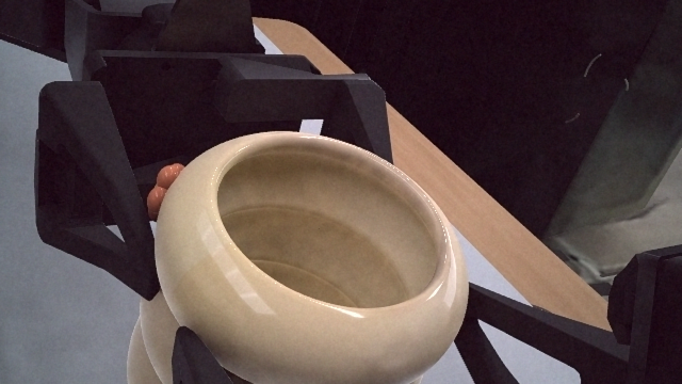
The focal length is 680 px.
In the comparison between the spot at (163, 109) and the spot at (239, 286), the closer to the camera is the spot at (239, 286).
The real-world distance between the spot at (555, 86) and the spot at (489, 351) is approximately 1.63 m.
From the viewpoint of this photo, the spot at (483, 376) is 0.23 m away.
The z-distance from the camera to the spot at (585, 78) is 1.74 m.
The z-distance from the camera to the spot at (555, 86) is 1.75 m.
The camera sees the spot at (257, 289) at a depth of 0.18 m.
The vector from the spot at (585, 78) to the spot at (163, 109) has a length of 1.63 m.
